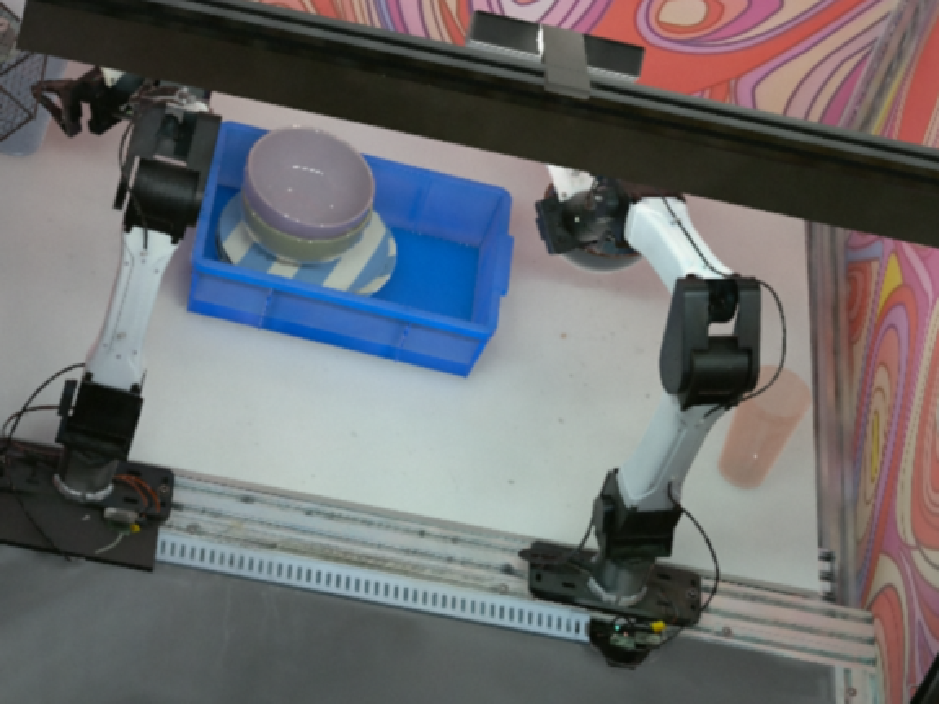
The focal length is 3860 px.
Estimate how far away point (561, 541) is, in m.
4.378
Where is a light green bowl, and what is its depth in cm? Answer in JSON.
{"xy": [321, 248], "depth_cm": 444.4}
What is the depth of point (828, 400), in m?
4.714
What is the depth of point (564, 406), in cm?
452.5
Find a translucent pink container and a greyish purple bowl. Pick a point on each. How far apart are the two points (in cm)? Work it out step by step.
Translucent pink container: pixel (742, 458), depth ≈ 446.8 cm
Greyish purple bowl: pixel (289, 162), depth ≈ 453.4 cm
Offset across the image ≈ 63.0 cm
Depth offset = 453.4 - 446.8 = 6.6 cm
Total distance = √(offset across the image² + depth offset²) = √(63.0² + 6.6²) = 63.3 cm
